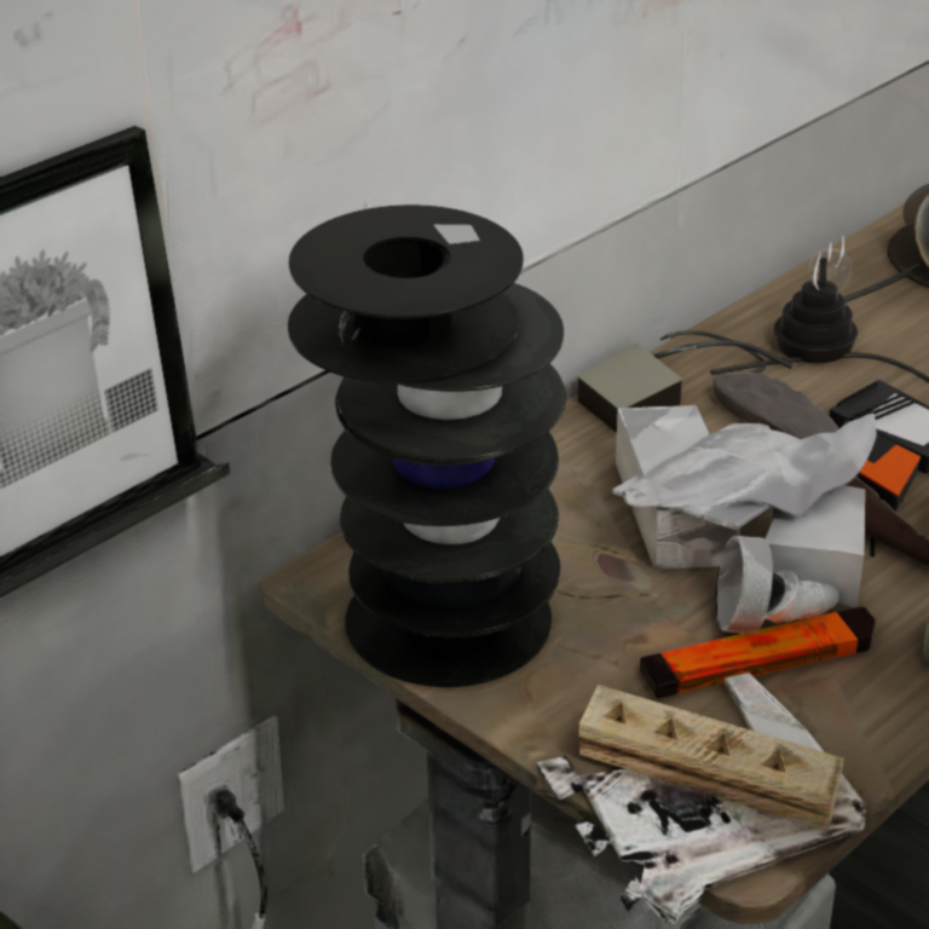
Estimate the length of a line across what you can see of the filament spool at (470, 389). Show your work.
Physical span ≈ 18.7 cm
Endpoints: (373, 444), (563, 339)
Span in the image = √((563 - 373)² + (444 - 339)²) = 217 px
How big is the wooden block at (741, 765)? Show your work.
Physical span ≈ 23.1 cm
Endpoints: (583, 717), (838, 795)
Span in the image = √((838 - 583)² + (795 - 717)²) = 267 px
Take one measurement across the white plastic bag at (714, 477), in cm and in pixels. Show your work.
Physical span ≈ 24.7 cm
Endpoints: (620, 484), (862, 467)
Span in the image = √((862 - 620)² + (484 - 467)²) = 243 px
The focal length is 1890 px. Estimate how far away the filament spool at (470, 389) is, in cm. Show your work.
Depth = focal length × physical span / span in the image = 1890 × 18.7 / 217 = 162.9 cm
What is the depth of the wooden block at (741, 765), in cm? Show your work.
Depth = focal length × physical span / span in the image = 1890 × 23.1 / 267 = 163.5 cm
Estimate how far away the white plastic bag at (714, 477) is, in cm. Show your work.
Depth = focal length × physical span / span in the image = 1890 × 24.7 / 243 = 192.1 cm
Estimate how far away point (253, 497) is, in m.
1.869
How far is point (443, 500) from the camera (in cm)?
166.2
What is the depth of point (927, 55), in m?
2.465
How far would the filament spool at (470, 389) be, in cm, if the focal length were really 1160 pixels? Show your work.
Depth = focal length × physical span / span in the image = 1160 × 18.7 / 217 = 100.0 cm
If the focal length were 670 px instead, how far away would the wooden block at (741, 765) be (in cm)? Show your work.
Depth = focal length × physical span / span in the image = 670 × 23.1 / 267 = 58.0 cm
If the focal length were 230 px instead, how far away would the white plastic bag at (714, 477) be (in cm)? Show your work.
Depth = focal length × physical span / span in the image = 230 × 24.7 / 243 = 23.4 cm
